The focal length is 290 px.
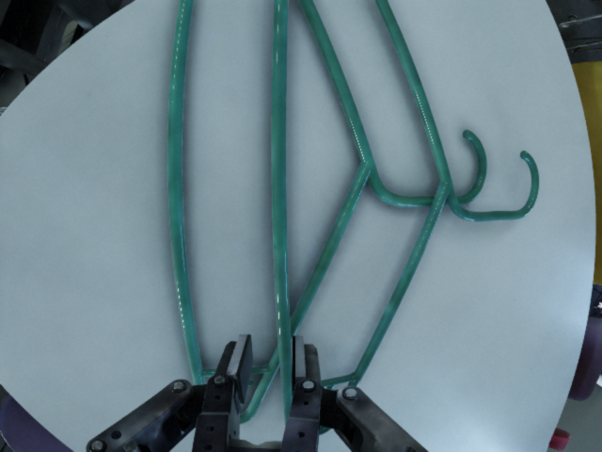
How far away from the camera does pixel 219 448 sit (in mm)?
76

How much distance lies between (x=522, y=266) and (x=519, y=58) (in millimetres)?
214

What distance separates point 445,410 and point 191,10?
17.72 inches

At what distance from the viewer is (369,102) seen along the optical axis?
17.5 cm

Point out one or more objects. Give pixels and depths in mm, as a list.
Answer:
- green hanger (424,234): 189 mm

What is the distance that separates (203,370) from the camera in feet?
0.606

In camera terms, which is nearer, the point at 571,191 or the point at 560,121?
the point at 560,121

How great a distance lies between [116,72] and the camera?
135 mm

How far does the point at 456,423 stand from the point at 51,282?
47.5cm

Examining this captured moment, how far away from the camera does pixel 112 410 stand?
0.594 feet

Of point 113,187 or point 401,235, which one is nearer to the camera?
point 113,187

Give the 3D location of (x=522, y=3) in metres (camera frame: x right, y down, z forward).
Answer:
(0.239, -0.240, 0.184)

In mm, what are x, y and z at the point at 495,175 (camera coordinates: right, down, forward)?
(169, -44, 213)

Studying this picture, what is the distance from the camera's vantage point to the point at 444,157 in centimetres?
17.9

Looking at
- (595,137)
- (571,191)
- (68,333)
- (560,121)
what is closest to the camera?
(68,333)

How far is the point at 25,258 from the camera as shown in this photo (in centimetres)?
14.2

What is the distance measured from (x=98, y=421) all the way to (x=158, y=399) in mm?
184

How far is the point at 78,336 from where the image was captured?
0.163 meters
